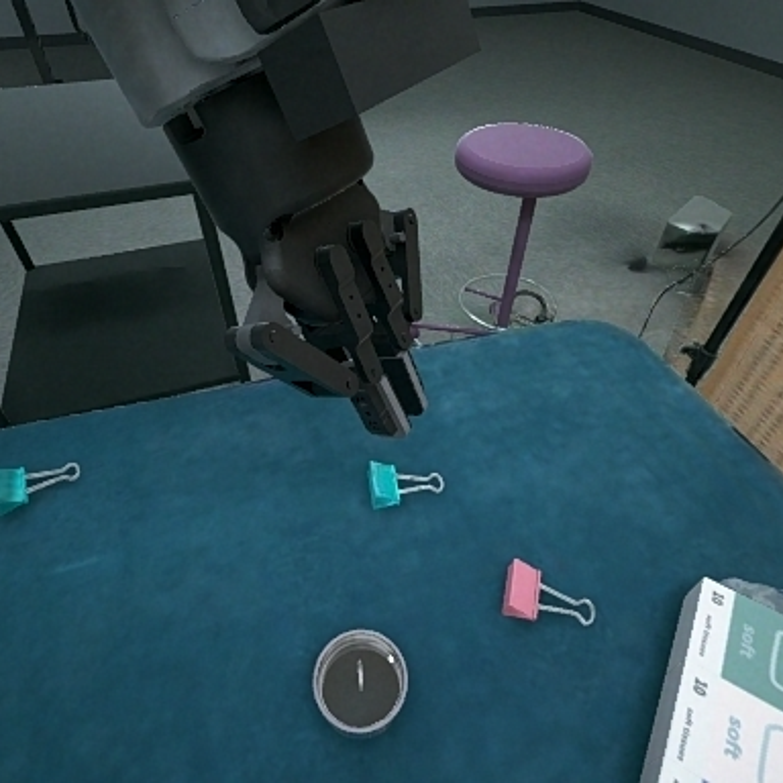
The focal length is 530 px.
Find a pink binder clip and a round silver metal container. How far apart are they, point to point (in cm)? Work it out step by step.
Pink binder clip: at (523, 594), depth ≈ 32.9 cm
Round silver metal container: at (374, 671), depth ≈ 30.1 cm
Difference across the image ≈ 9.8 cm
Depth difference = 32.9 − 30.1 = 2.8 cm
Straight-line distance = √(difference across the image² + depth difference²) = √(9.8² + 2.8²) = 10.2 cm
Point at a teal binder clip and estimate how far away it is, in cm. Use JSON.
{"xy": [382, 490], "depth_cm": 38.1}
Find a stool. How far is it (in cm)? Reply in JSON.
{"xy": [565, 162], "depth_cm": 110.4}
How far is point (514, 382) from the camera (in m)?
0.478
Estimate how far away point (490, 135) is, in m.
1.205
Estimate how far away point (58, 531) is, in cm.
36.9
